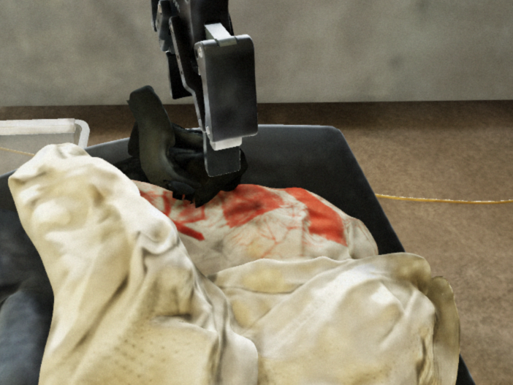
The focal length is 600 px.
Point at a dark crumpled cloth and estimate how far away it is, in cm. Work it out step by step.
Pixel: (172, 167)
Edges: (134, 123), (231, 190)
Size in the image = sqrt((231 - 134)^2 + (190 - 123)^2) = 118 px
Real size: about 8.3 cm
Depth = focal length * real size / size in the image = 600 * 8.3 / 118 = 42.2 cm
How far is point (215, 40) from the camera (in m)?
0.314
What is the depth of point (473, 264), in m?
1.156
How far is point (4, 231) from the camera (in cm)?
39.3
